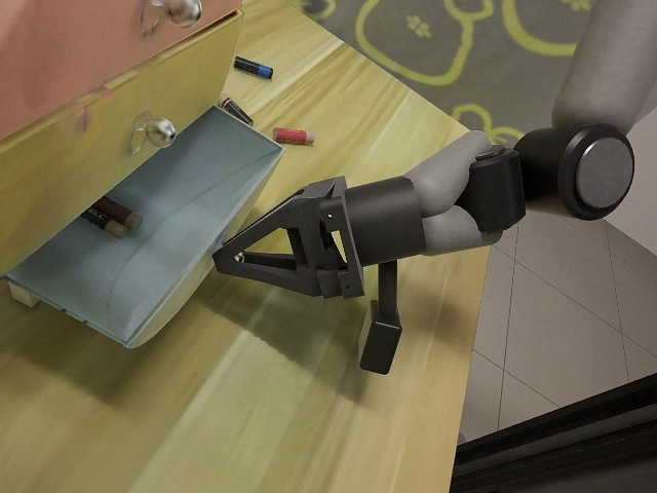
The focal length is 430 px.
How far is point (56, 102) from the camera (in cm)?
17.9
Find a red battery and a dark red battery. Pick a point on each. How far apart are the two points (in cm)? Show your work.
Red battery: at (299, 135), depth ~ 50.6 cm
Dark red battery: at (108, 206), depth ~ 32.3 cm
Gap in the image plane ~ 16.6 cm
Depth gap = 50.6 - 32.3 = 18.3 cm
Total distance = sqrt(gap in the image plane**2 + depth gap**2) = sqrt(16.6**2 + 18.3**2) = 24.7 cm
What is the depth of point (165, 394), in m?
0.295
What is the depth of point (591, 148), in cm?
27.2
